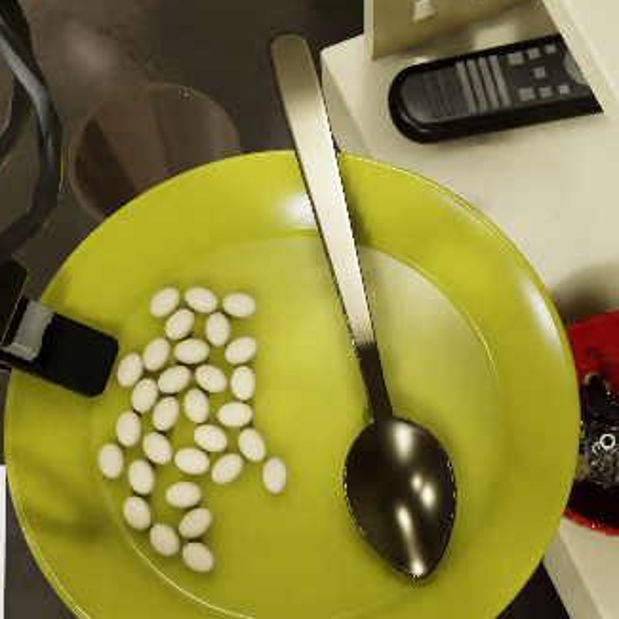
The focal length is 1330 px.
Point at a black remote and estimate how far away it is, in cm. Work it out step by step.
Position in the image: (431, 115)
Opposite edges: (484, 49), (499, 131)
Size in pixels = √((499 - 484)² + (131 - 49)²) = 83 px
True size ≈ 5.2 cm
Depth = focal length · true size / size in pixels = 1330 · 5.2 / 83 = 83.3 cm
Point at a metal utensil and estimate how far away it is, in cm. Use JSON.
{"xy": [393, 461], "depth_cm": 45.5}
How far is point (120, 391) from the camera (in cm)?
46.0
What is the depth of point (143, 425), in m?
0.456
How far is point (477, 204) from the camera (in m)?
0.801
